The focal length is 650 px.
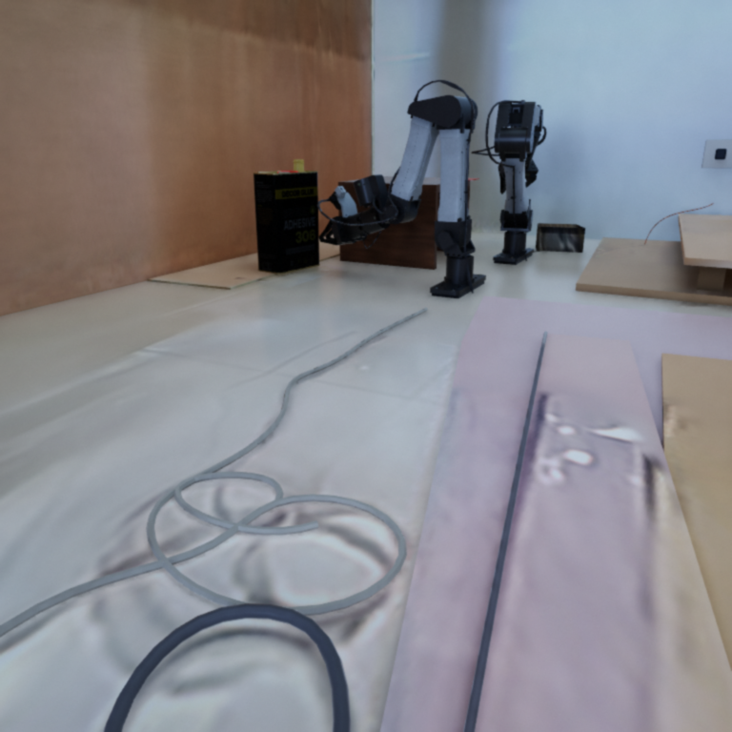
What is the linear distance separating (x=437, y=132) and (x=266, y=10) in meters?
0.80

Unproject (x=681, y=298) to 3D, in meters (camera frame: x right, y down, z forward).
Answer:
(0.675, -0.144, 1.385)

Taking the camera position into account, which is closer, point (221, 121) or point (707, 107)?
point (221, 121)

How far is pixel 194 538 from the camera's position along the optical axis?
0.56 metres

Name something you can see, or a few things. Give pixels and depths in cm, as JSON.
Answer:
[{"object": "small open-topped box", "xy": [553, 233], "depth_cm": 200.0}, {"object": "grey-blue cord", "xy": [266, 432], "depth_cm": 75.4}]

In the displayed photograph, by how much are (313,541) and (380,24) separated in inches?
91.61

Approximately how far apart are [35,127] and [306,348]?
2.468 ft

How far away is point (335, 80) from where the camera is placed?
88.00 inches

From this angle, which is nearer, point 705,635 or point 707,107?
point 705,635

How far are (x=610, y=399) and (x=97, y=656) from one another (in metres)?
0.64

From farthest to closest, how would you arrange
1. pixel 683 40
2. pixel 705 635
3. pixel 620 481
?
pixel 683 40
pixel 620 481
pixel 705 635

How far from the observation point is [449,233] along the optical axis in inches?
56.51

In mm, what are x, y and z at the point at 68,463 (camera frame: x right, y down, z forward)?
(-321, 105, 697)

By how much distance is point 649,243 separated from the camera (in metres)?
2.04

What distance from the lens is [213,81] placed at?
1720 millimetres

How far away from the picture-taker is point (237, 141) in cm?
183.9

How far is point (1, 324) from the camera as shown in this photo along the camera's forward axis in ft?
4.04

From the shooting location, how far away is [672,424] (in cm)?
75.6
